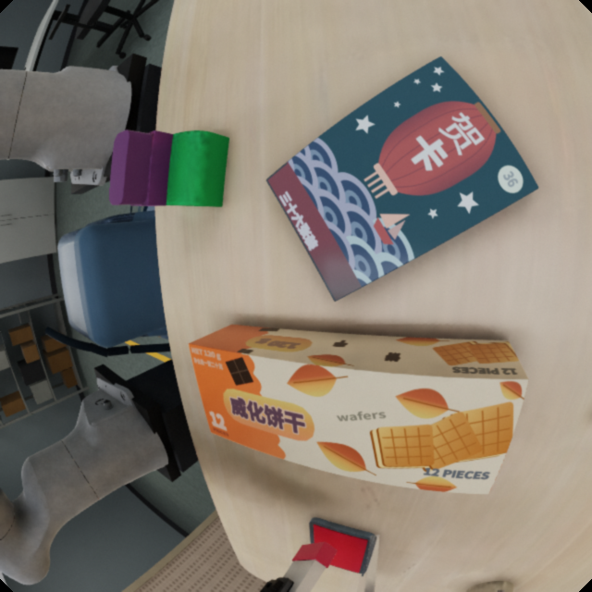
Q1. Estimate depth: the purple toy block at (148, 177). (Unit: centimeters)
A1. Estimated at 18.7 centimetres.

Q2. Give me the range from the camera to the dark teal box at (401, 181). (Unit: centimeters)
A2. The camera is 14.3 centimetres from the dark teal box at (401, 181).

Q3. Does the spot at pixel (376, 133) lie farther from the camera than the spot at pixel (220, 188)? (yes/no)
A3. no

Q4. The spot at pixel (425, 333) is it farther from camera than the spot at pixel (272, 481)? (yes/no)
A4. no

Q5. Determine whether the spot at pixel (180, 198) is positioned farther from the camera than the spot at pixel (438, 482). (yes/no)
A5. yes

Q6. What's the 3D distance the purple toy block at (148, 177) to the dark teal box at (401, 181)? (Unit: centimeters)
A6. ~18.3 centimetres

